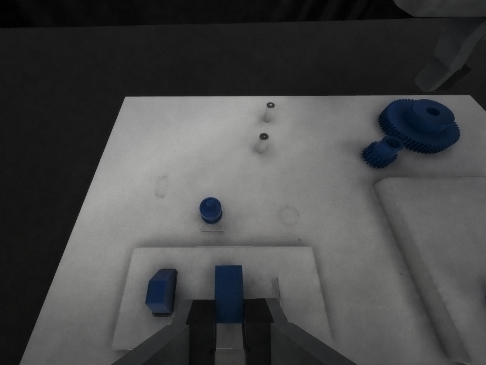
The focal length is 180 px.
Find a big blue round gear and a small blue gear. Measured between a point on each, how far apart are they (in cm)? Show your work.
Big blue round gear: pixel (428, 132), depth ≈ 15.9 cm
Small blue gear: pixel (373, 152), depth ≈ 15.0 cm
Difference in the image plane ≈ 5.9 cm
Depth difference = 15.9 − 15.0 = 0.9 cm
Total distance = √(difference in the image plane² + depth difference²) = √(5.9² + 0.9²) = 6.0 cm
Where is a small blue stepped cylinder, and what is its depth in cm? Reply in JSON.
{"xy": [214, 211], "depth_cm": 11.0}
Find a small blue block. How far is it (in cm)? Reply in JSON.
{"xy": [164, 299], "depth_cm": 9.0}
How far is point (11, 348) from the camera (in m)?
0.104
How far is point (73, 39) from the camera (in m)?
0.271
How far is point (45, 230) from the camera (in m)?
0.136
